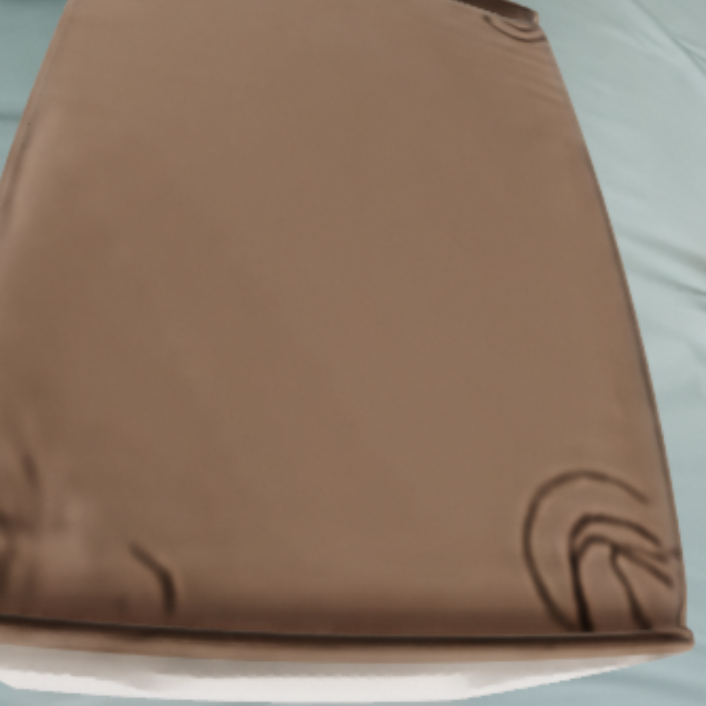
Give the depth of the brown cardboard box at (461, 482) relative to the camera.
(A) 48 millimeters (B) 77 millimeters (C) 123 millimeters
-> C
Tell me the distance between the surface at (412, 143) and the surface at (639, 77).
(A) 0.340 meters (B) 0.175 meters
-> A
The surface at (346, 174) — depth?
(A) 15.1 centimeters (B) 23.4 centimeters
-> A
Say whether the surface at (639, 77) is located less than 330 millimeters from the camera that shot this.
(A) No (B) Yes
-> A
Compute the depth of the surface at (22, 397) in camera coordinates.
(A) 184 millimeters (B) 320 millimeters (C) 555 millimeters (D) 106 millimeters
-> D
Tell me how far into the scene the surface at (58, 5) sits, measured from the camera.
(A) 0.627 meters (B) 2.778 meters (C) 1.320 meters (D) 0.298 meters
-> D
